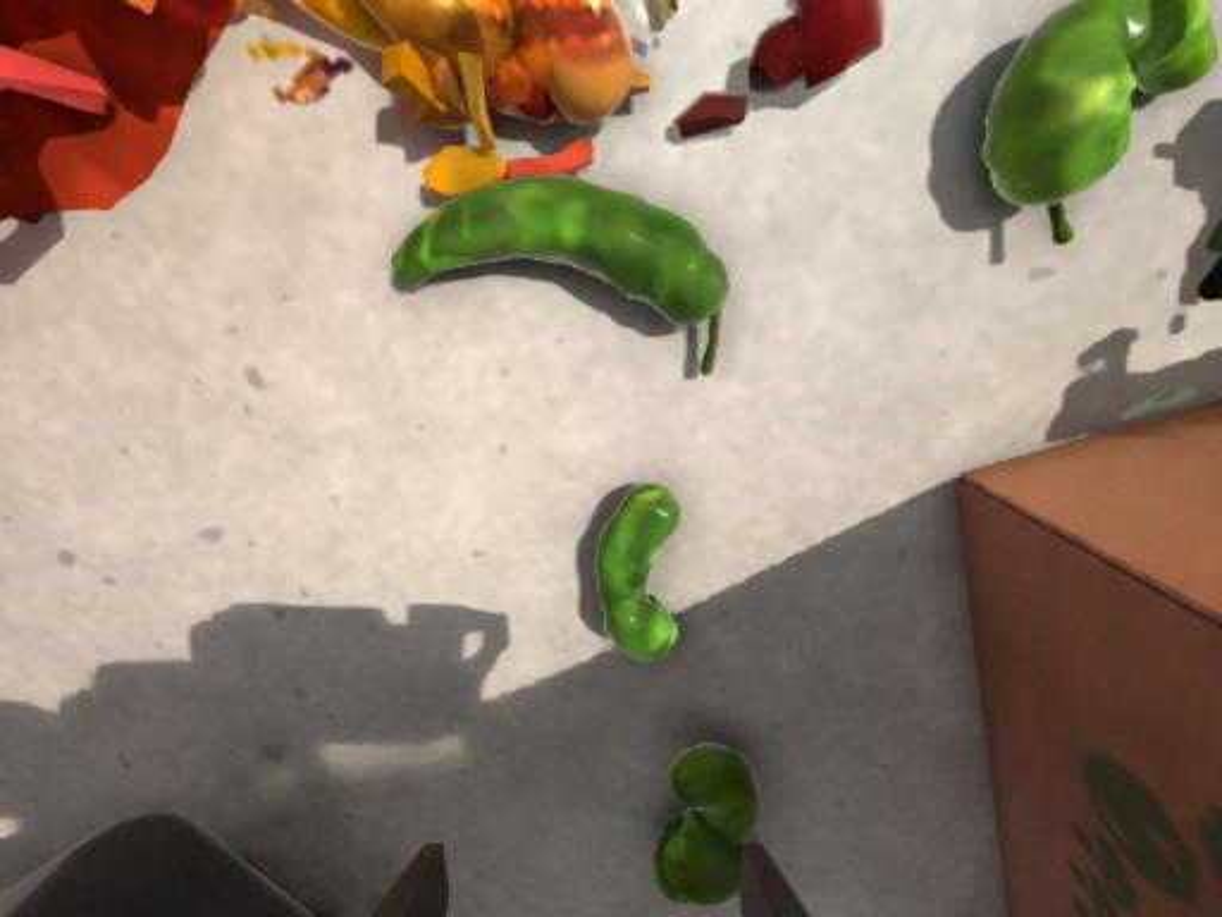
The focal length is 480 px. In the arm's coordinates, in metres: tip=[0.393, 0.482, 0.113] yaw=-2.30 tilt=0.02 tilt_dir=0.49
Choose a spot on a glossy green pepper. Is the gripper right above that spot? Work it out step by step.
Glossy green pepper: at (1068, 72)
Where the gripper would land: (606, 578)
Error right in the image ≈ 0.121 m
Error up in the image ≈ 0.155 m
Image right, in the arm's axes = (cos(yaw), sin(yaw)) = (cos(-2.30), sin(-2.30)) = (-0.666, -0.746)
Image up, in the arm's axes = (-sin(yaw), cos(yaw)) = (0.746, -0.666)
Move = error right × image right + error up × image up = 0.121 × (-0.666, -0.746) + 0.155 × (0.746, -0.666) = (0.035, -0.193) m
New position = tip + move = (0.393, 0.482) + (0.035, -0.193) = (0.428, 0.289) m
Length of the move = √(0.035² + (-0.193)²) = 0.196 m
Lined up (within 0.02 m)? 0.196 ≥ 0.02, so no
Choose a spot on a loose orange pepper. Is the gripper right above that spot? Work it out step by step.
Loose orange pepper: at (545, 60)
Where the gripper would land: (606, 578)
Error right in the image ≈ -0.017 m
Error up in the image ≈ 0.160 m
Image right, in the arm's axes = (cos(yaw), sin(yaw)) = (cos(-2.30), sin(-2.30)) = (-0.666, -0.746)
Image up, in the arm's axes = (-sin(yaw), cos(yaw)) = (0.746, -0.666)
Move = error right × image right + error up × image up = -0.017 × (-0.666, -0.746) + 0.160 × (0.746, -0.666) = (0.131, -0.094) m
New position = tip + move = (0.393, 0.482) + (0.131, -0.094) = (0.524, 0.388) m
Length of the move = √(0.131² + (-0.094)²) = 0.161 m
Lined up (within 0.02 m)? 0.161 ≥ 0.02, so no
